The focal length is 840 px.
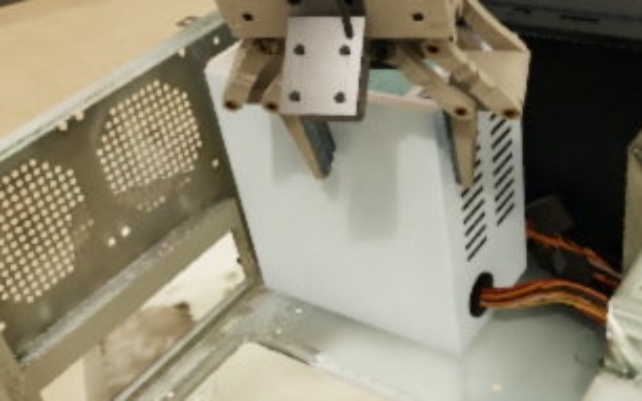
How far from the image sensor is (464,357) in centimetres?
44.7

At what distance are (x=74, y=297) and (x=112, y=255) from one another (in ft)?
0.10

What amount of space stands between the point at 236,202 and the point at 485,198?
0.522 feet

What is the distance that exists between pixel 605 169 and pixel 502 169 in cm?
5.8

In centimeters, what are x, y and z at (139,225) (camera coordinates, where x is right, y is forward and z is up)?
(-9.7, 45.5, -1.4)

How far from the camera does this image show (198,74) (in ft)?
1.52

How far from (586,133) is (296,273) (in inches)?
7.12

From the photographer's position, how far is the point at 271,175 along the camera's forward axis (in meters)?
0.46

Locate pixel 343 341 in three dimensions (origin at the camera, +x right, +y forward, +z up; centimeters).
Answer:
(1.2, 47.4, -7.9)

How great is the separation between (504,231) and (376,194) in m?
0.09

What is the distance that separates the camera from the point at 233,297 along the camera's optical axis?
1.718 ft

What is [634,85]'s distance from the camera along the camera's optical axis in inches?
16.04

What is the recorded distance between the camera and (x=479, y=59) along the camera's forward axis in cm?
33.3

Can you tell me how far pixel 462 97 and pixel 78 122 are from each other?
0.19 meters

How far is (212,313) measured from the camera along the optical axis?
0.51 m

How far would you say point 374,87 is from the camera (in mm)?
392

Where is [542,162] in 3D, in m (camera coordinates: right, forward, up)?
(0.123, 0.468, 0.021)

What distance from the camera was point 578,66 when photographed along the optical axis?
1.382 feet
